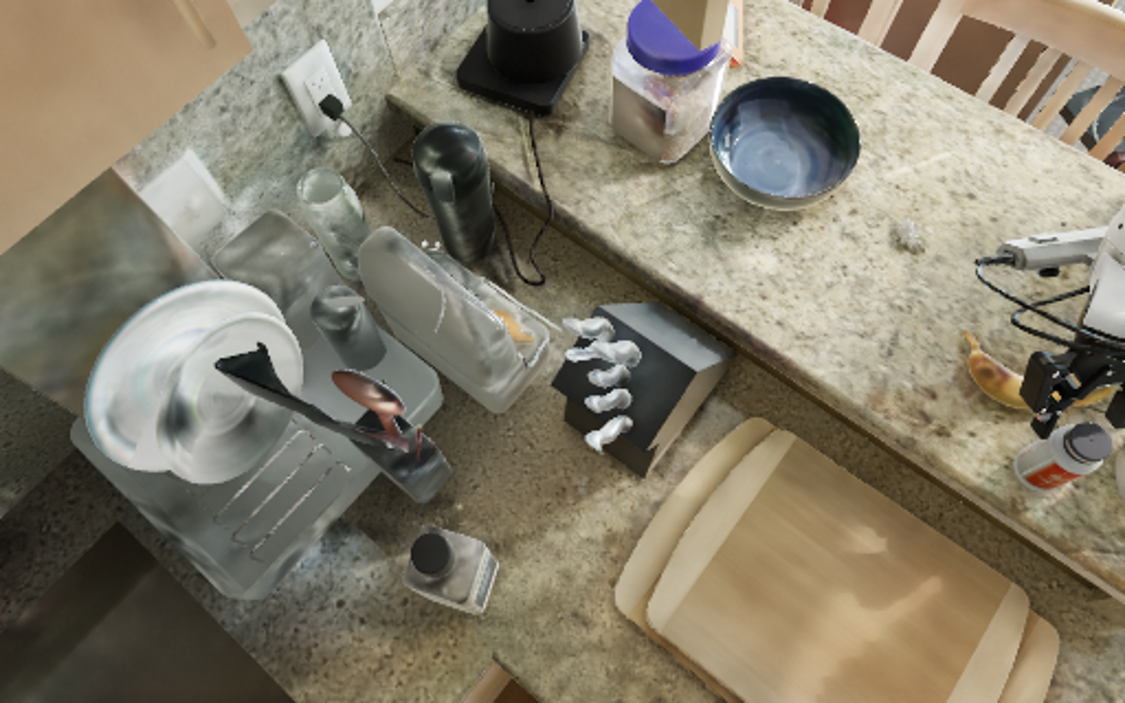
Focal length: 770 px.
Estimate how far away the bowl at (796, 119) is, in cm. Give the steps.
True span ≈ 18.5 cm
Edge pixels: (710, 143), (860, 143)
Apparent span = 860 - 710 = 150 px
Depth = focal length · true span / apparent span = 770 · 18.5 / 150 = 95.0 cm
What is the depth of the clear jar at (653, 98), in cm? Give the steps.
True span ≈ 14.1 cm
Edge pixels: (611, 98), (720, 100)
Apparent span = √((720 - 611)² + (100 - 98)²) = 109 px
Depth = focal length · true span / apparent span = 770 · 14.1 / 109 = 99.6 cm
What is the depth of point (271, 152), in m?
1.002
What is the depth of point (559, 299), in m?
1.093
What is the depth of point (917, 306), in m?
0.942
